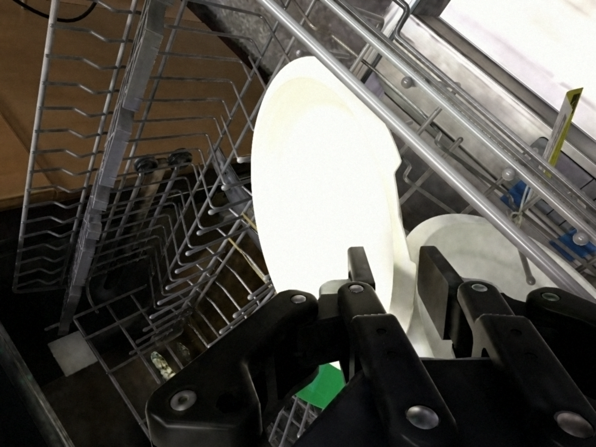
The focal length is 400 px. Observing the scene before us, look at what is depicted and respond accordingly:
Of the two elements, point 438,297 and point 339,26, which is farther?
point 339,26

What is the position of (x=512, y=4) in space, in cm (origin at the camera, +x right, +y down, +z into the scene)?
(30.0, -30.6, 55.6)

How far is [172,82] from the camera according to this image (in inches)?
30.16

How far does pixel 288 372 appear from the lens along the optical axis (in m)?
0.12

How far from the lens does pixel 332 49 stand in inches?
37.66

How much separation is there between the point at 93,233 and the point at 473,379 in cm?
33.7

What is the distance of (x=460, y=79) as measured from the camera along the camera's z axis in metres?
0.60

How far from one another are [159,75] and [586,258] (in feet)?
1.99

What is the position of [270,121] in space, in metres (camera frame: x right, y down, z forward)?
(-0.018, -0.067, 0.260)

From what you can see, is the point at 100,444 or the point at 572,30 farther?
the point at 100,444

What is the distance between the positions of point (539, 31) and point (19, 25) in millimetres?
798

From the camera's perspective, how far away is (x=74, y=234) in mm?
458

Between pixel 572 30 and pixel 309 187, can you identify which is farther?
pixel 572 30

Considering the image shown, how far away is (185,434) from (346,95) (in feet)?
0.47

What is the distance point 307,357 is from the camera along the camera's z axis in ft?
0.40

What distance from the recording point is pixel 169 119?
399 millimetres

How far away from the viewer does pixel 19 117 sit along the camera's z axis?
524 mm
